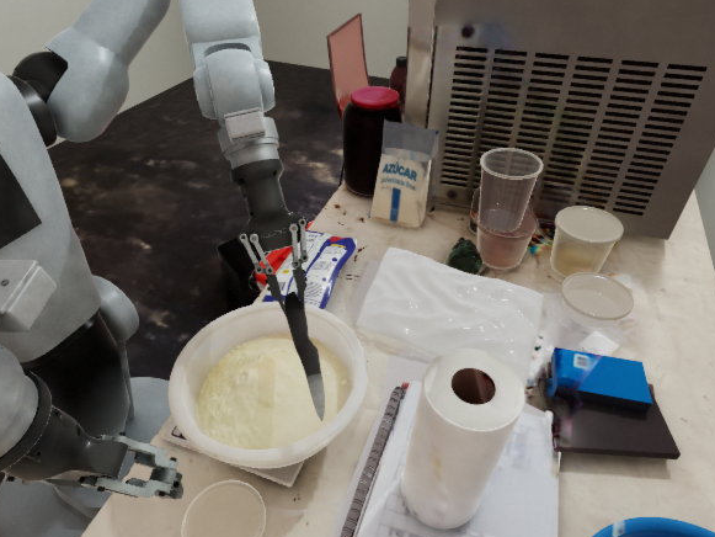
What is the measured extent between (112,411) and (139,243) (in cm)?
156.1

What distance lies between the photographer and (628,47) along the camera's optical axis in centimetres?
83.9

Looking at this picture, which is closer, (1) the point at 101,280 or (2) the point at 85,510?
(1) the point at 101,280

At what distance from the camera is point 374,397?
766 millimetres

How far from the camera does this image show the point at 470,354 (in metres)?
0.52

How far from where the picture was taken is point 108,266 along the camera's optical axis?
2234 mm

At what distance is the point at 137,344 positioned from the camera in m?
1.87

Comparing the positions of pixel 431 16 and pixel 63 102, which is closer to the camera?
pixel 63 102

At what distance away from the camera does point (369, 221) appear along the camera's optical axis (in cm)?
112.8

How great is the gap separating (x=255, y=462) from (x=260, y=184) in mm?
332

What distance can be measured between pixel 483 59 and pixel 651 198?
0.43 m

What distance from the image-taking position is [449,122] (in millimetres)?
1021

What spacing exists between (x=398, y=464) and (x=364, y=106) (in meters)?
0.75

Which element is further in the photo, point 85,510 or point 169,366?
point 169,366

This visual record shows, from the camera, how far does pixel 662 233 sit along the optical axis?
101.8 cm

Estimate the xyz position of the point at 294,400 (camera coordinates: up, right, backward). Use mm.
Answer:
(-177, -84, -648)

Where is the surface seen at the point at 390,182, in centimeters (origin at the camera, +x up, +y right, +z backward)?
(18.5, 7.1, -106.6)

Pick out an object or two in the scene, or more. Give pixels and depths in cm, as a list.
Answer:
- white paper roll (465, 416): 46.2 cm
- dark box (575, 431): 67.9 cm
- dark green crumpled bag (463, 253): 96.4 cm
- white plastic bag (405, 286): 90.1 cm
- black handled knife (302, 334): 60.7 cm
- translucent pink curved slab (350, 65): 196.2 cm
